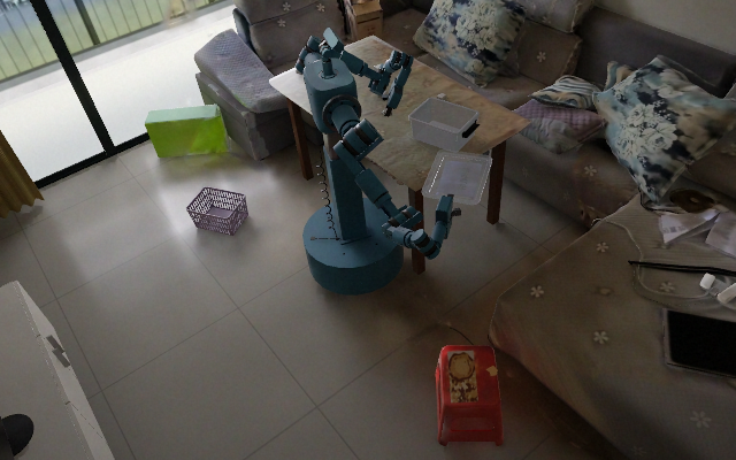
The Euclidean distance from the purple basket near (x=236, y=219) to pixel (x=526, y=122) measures 185 cm.
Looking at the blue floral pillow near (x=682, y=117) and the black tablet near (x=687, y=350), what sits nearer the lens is the black tablet.
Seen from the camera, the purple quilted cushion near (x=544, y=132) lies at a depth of 339 cm.
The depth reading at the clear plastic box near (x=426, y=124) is 290 cm.
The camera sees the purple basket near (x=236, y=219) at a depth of 371 cm.
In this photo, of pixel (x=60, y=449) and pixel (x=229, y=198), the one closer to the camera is pixel (x=60, y=449).
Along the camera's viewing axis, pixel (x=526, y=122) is 304 cm out.
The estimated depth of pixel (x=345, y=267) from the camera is 307 cm.
